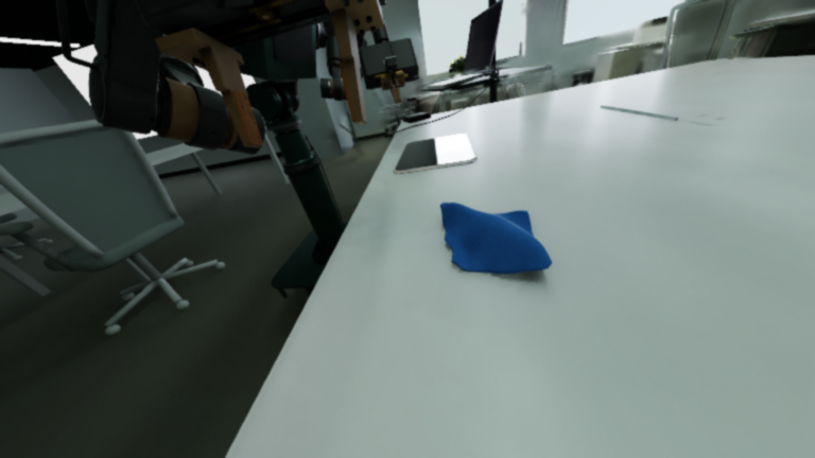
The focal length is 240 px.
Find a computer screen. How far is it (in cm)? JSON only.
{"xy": [481, 56], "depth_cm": 114.6}
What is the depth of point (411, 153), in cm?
56.3
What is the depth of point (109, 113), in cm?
22.4
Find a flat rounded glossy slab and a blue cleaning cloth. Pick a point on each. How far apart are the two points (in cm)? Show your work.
Flat rounded glossy slab: at (433, 158), depth ≈ 49.5 cm
Blue cleaning cloth: at (505, 251), depth ≈ 19.6 cm
Gap across the image ≈ 16.8 cm
Depth gap = 49.5 - 19.6 = 29.9 cm
Distance = sqrt(gap across the image^2 + depth gap^2) = sqrt(16.8^2 + 29.9^2) = 34.3 cm
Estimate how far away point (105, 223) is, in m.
1.138
